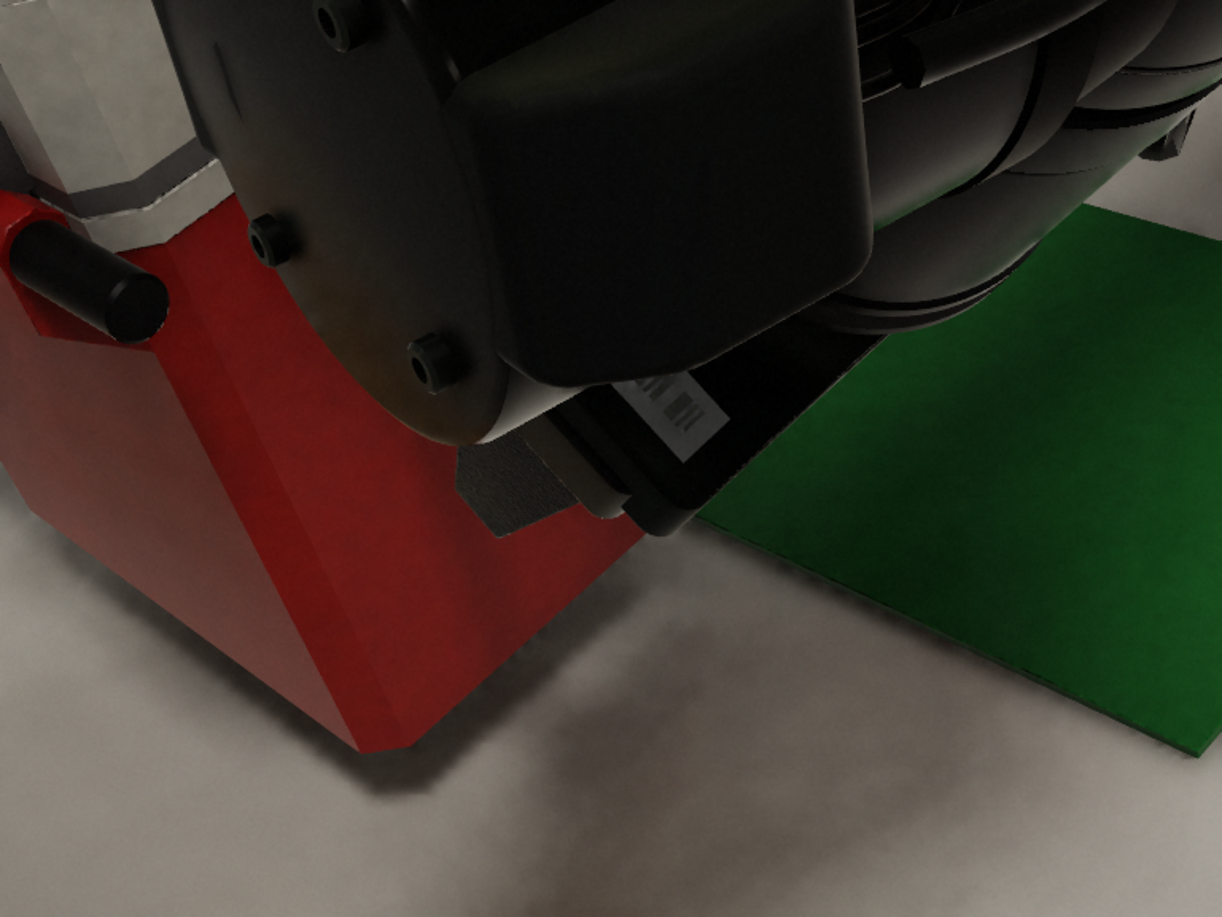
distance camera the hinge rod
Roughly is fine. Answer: Roughly 13 in from the viewpoint.
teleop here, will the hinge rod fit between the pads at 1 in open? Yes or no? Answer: Yes.
